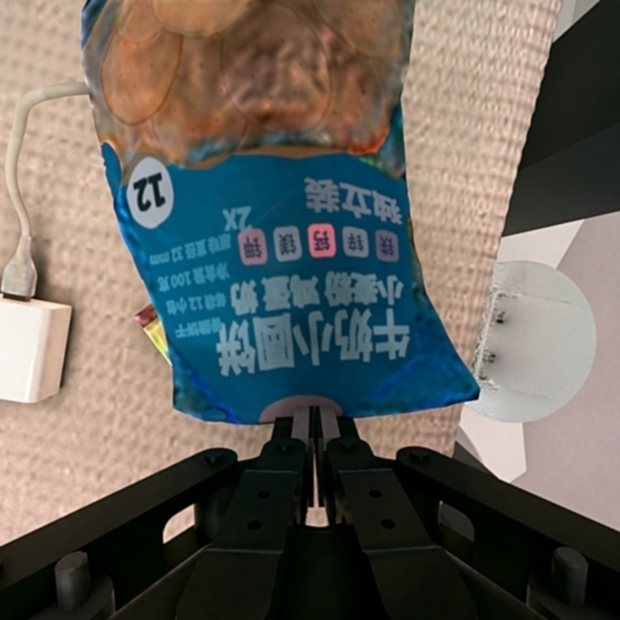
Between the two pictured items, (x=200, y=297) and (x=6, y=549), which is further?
(x=200, y=297)

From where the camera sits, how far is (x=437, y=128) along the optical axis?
24.1cm

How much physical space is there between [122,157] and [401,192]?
3.62 inches

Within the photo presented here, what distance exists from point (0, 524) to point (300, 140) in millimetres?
281

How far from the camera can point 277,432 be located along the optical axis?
0.424ft

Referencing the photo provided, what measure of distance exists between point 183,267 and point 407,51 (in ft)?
0.338

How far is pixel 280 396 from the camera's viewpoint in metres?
0.140

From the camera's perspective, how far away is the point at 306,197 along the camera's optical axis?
118 mm

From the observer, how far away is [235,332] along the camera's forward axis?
13.4cm

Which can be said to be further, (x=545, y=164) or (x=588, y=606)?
(x=545, y=164)

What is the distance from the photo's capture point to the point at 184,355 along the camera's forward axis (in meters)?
0.139

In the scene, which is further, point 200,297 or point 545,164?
point 545,164

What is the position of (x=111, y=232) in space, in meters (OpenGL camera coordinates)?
(-0.116, 0.045, -0.231)

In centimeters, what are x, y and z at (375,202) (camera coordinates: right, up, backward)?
(2.1, 3.5, -12.8)

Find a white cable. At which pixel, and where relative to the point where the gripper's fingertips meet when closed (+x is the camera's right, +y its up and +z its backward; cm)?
(61,92), offset (-9.2, 12.4, 0.3)

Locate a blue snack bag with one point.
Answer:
(291, 143)

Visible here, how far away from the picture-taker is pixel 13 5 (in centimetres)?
22.1

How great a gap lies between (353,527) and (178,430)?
0.640 feet

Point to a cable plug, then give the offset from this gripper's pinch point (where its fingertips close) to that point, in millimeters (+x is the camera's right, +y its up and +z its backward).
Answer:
(17, 282), offset (-158, 59, -65)

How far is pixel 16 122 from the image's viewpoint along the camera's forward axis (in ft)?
0.522
